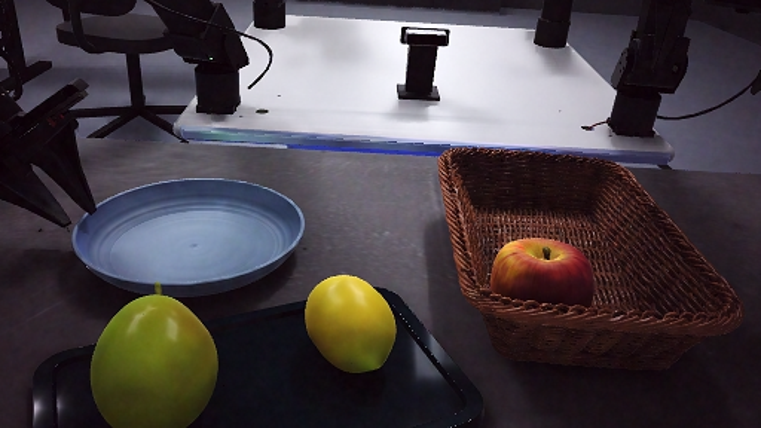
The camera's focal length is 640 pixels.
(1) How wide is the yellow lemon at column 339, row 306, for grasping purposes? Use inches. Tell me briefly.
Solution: About 2.7 in.
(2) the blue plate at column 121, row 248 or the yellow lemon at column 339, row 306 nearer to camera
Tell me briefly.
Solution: The yellow lemon is closer to the camera.
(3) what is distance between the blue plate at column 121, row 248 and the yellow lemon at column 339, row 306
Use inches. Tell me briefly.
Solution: Best guess: 10.0 in.
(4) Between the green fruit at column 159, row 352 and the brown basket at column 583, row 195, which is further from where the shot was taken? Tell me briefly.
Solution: The farther one is the brown basket.
